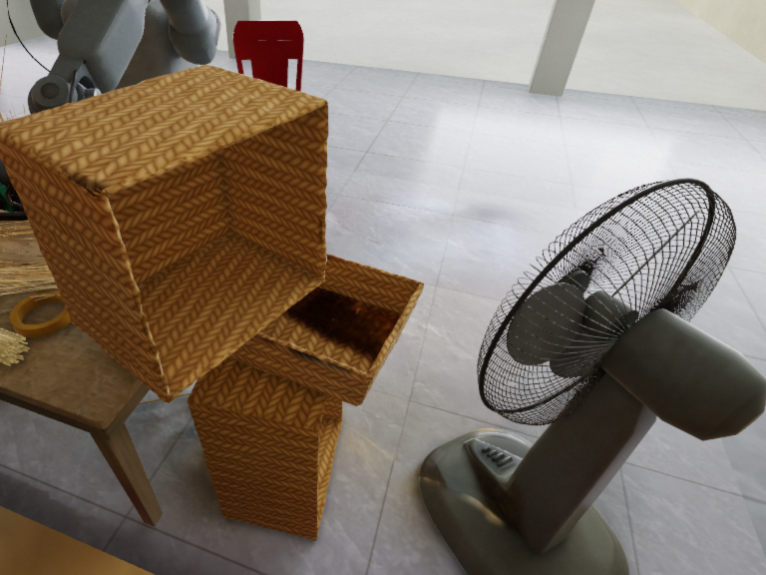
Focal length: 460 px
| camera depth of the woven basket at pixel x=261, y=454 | 0.78 metres |
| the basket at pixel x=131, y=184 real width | 0.41 metres |
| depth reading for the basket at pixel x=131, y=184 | 0.43 metres |
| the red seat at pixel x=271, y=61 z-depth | 2.13 metres |
